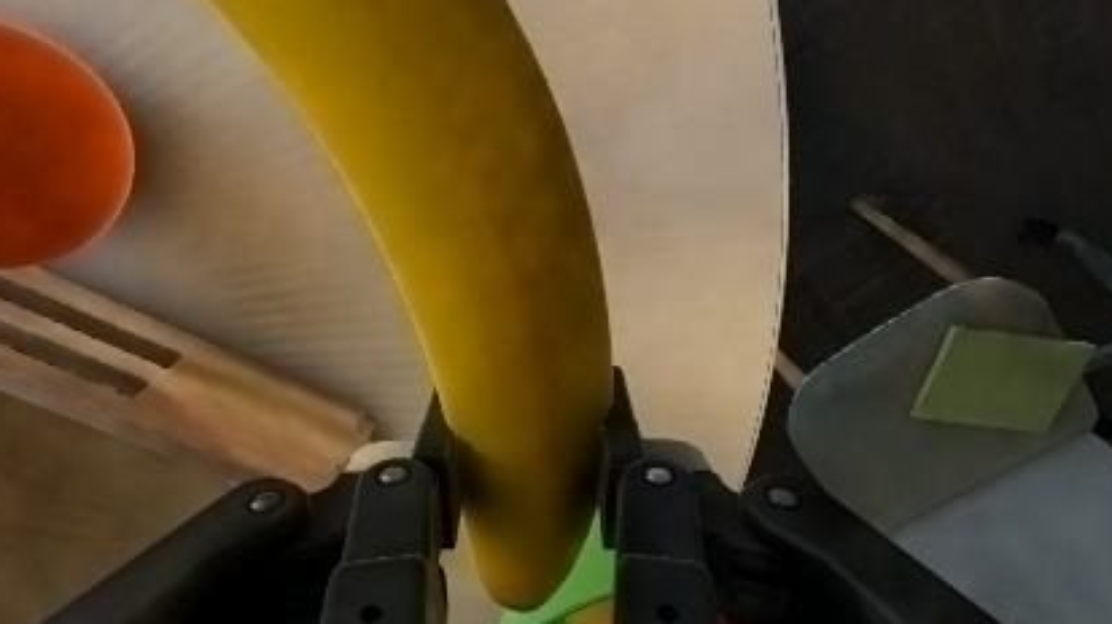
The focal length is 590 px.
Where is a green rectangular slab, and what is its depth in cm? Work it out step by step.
Location: (981, 367)
Opposite edges: (930, 371), (1071, 388)
Apparent size = √((1071 - 930)² + (388 - 371)²) = 142 px
Physical size ≈ 24.7 cm
Distance from the camera = focal length × physical size / apparent size = 590 × 24.7 / 142 = 102.6 cm
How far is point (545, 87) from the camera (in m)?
0.09
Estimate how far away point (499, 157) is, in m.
0.09
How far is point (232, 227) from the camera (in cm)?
21.6
